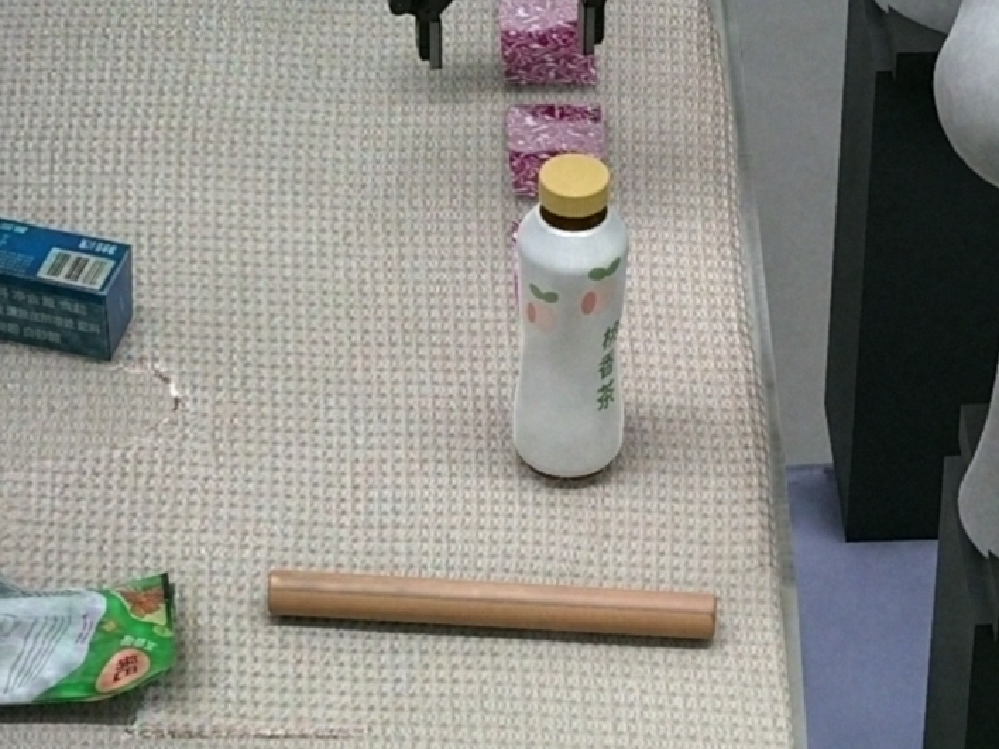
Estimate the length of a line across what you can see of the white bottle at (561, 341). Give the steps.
True size ≈ 5.2 cm
Endpoints: (522, 341), (617, 343)
Size in pixels = sqrt((617 - 522)^2 + (343 - 341)^2) = 95 px
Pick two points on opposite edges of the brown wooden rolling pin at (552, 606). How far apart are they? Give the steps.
True size ≈ 24.1 cm
Endpoints: (268, 591), (716, 616)
Size in pixels = sqrt((716 - 268)^2 + (616 - 591)^2) = 449 px
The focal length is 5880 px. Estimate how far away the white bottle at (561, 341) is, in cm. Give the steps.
Distance = focal length * true size / size in pixels = 5880 * 5.2 / 95 = 321.9 cm
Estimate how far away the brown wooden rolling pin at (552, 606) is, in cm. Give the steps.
Distance = focal length * true size / size in pixels = 5880 * 24.1 / 449 = 315.6 cm
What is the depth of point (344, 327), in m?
3.365
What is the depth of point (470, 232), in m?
3.438
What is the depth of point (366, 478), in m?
3.264
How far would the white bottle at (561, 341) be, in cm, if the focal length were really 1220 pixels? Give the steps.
Distance = focal length * true size / size in pixels = 1220 * 5.2 / 95 = 66.8 cm
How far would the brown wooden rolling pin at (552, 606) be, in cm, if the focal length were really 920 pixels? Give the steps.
Distance = focal length * true size / size in pixels = 920 * 24.1 / 449 = 49.4 cm
